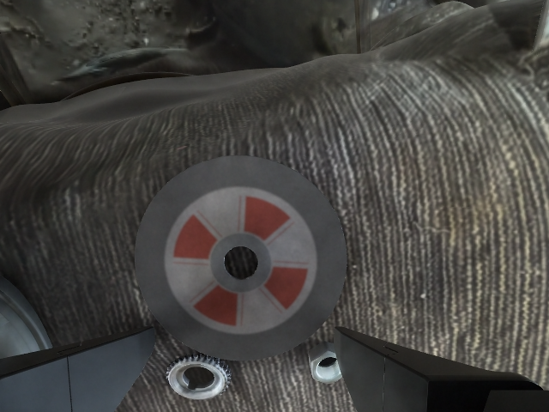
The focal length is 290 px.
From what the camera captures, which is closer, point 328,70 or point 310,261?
point 310,261

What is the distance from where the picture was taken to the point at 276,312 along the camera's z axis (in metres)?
0.14

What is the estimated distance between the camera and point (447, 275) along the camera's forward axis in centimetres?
13.8

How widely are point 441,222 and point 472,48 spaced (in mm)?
105

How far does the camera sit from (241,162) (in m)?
0.13

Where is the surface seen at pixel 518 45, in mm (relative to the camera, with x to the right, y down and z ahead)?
(127, -84, 150)

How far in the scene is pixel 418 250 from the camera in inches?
5.37

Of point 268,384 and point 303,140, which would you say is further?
point 268,384

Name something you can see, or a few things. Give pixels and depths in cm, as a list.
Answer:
- small silver gear ring (208, 379): 15.5 cm
- grey grinding disc (310, 286): 13.5 cm

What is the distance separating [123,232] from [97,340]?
4.7 centimetres

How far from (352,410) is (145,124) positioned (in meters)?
0.21

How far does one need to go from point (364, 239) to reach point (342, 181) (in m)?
0.03

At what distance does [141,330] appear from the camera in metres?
0.13

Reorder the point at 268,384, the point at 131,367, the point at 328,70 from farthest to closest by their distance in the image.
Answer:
the point at 328,70 > the point at 268,384 > the point at 131,367

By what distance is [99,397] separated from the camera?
0.10 m

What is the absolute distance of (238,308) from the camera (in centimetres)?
13.6

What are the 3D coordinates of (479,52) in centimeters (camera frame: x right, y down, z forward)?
(11.2, -8.4, 15.7)

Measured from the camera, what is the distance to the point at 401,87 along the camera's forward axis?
15.0 cm
